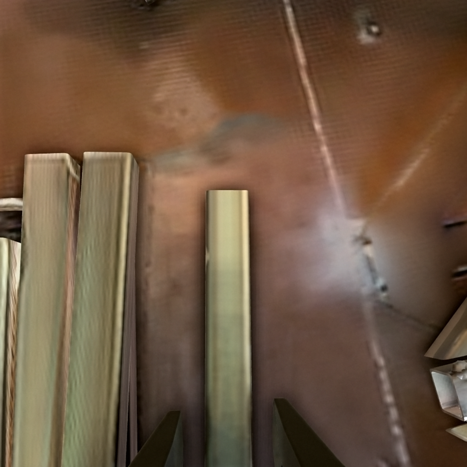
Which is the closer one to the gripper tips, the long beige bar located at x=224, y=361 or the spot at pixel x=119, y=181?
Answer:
long beige bar located at x=224, y=361
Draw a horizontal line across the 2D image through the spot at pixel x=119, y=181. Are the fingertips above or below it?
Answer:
below
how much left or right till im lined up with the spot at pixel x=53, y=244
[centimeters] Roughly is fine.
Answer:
left 5
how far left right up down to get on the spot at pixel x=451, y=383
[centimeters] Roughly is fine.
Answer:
right 6, up 0
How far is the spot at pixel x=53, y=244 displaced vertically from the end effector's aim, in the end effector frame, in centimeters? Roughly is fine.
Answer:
up 4
